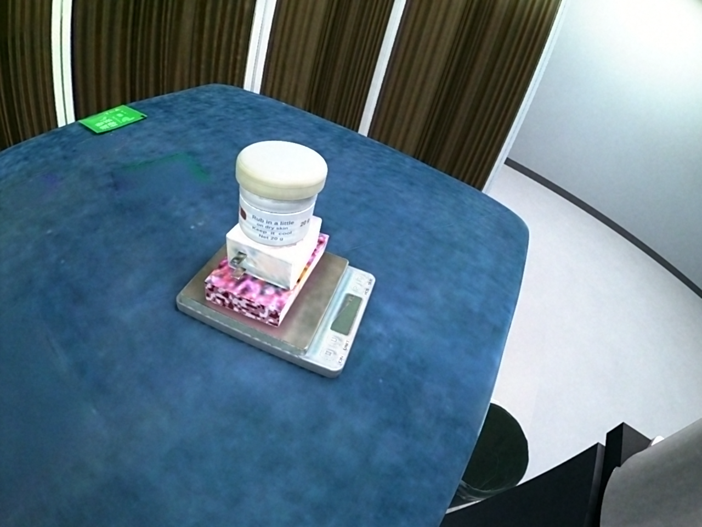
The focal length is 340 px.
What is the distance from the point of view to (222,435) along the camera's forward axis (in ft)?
0.574

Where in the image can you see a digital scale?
[326,307]

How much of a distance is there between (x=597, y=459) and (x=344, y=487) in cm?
22.0

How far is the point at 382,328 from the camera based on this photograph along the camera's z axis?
0.269 meters

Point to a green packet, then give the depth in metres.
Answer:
[128,114], 0.459 metres

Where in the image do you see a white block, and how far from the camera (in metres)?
[282, 265], 0.210 metres

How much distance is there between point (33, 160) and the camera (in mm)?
324

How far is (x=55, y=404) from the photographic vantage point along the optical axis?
148 millimetres

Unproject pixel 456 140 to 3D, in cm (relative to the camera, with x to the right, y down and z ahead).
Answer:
(36.3, -42.4, 110.2)

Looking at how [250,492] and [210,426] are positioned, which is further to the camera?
[210,426]

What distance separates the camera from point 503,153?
106.9 centimetres

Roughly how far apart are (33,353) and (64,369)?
0.109ft

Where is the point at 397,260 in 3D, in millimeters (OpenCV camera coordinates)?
(46, -3, 339)

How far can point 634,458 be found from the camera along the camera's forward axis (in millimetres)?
178

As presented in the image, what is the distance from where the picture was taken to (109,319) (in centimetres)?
20.7

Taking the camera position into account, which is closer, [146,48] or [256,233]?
[256,233]

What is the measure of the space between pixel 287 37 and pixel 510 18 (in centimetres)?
68.2

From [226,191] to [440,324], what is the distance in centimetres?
26.4

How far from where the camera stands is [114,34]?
537mm

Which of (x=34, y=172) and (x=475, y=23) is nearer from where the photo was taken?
(x=34, y=172)
